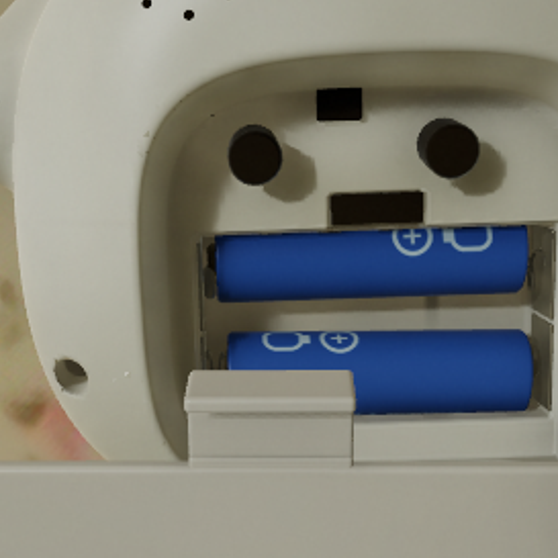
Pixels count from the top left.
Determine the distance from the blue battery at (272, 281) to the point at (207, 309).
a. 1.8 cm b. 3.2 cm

a

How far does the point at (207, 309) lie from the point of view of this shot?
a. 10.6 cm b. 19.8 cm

b

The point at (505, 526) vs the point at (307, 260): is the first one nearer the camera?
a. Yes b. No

a

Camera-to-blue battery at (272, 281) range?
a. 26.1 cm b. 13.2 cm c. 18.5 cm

c

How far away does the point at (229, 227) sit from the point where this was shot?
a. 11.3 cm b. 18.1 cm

b

